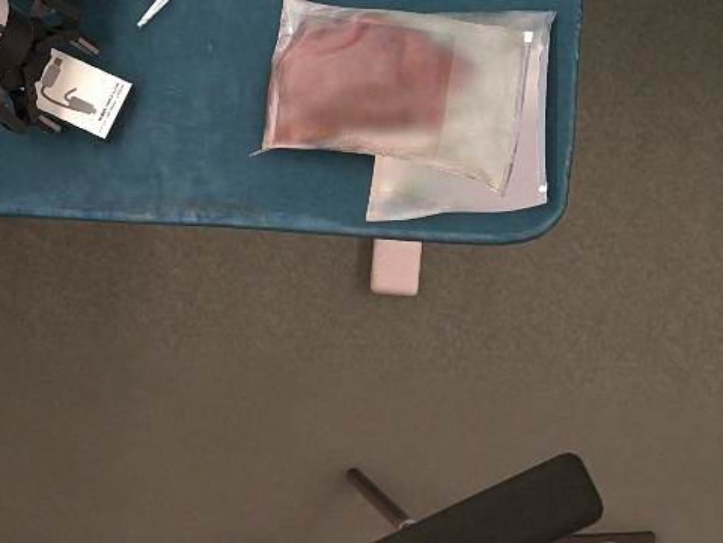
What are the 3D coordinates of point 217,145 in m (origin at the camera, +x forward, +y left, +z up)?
(2.031, 0.157, 0.137)

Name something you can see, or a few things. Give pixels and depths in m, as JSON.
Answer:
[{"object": "bag", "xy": [324, 86], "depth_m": 1.976}]

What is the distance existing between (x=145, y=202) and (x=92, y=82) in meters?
0.14

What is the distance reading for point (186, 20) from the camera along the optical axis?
6.740 ft

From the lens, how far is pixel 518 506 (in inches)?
37.85

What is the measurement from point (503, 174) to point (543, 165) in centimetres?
6.6

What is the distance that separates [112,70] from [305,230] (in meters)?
0.28

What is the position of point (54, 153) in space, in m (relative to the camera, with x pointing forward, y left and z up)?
(2.037, 0.336, 0.130)

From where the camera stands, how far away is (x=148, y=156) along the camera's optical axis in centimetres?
203.2

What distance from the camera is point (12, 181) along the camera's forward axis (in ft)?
6.67

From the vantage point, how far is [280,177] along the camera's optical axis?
202.3 centimetres

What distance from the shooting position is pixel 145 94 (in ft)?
6.70

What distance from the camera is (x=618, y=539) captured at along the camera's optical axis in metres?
2.60

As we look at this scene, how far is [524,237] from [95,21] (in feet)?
1.74

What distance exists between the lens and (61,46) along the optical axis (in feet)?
6.74
